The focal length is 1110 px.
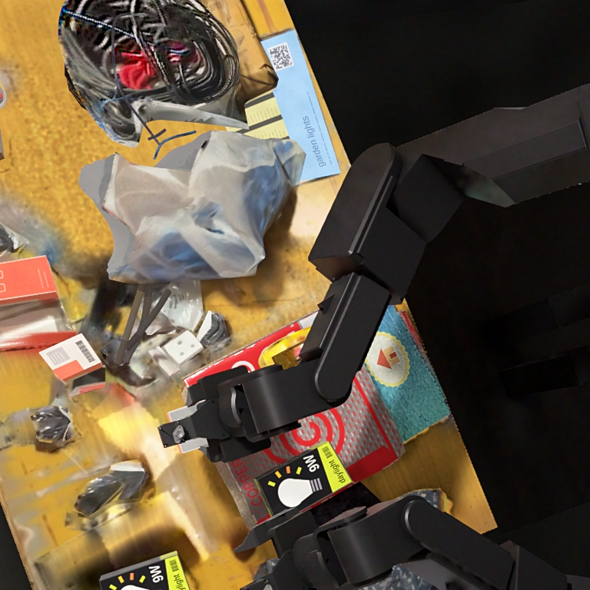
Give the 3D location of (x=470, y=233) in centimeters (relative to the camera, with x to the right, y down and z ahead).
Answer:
(33.1, -11.5, 209.4)

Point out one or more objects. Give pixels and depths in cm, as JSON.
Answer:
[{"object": "black green bulb box", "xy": [301, 480], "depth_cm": 137.3}, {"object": "orange box", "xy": [35, 273], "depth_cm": 142.0}]

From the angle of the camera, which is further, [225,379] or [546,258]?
[546,258]

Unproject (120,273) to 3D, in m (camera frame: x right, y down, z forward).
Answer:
(-0.224, -0.028, 1.431)

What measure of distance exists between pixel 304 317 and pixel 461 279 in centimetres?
66.9

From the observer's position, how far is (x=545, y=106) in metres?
1.16

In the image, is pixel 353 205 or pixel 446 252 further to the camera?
pixel 446 252

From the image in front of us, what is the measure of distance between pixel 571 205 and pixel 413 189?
0.93 m

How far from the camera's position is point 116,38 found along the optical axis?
1411 millimetres

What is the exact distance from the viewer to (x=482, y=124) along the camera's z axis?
1.23m

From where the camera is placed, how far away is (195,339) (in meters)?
1.47

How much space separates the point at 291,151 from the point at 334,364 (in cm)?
41.8

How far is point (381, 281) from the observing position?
1.27 m

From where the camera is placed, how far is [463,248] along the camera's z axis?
2.09m

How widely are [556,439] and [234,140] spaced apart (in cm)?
98.4

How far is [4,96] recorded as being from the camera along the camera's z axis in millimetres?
1453

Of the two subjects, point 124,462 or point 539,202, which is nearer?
point 124,462

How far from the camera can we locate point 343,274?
1.29 m
